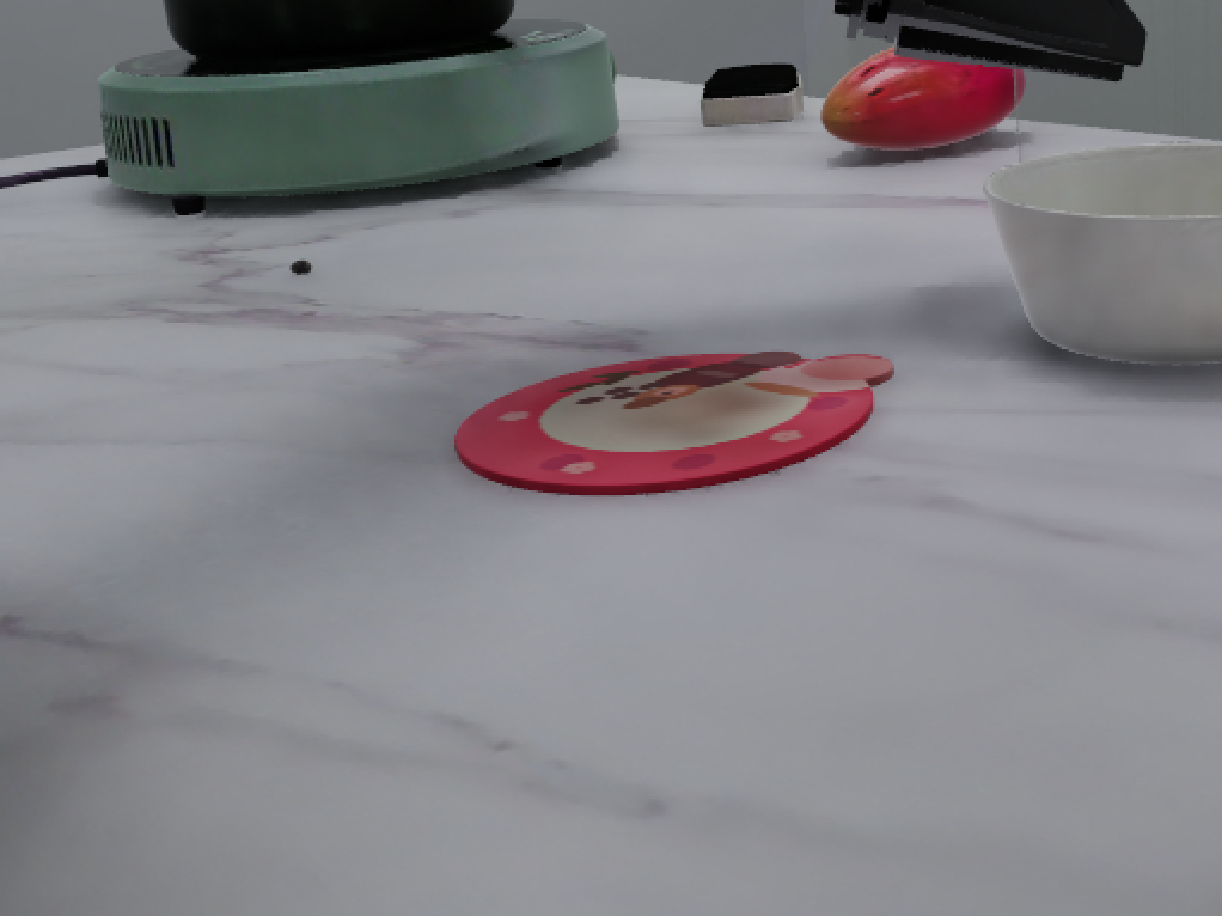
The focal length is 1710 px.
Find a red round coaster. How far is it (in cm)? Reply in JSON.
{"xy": [723, 402], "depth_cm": 47.8}
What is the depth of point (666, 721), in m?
0.309
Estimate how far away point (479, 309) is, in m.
0.612
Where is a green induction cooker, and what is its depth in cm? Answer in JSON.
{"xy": [412, 132], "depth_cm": 82.5}
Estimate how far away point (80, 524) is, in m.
0.424
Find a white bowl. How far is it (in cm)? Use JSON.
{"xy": [1113, 259], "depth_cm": 48.1}
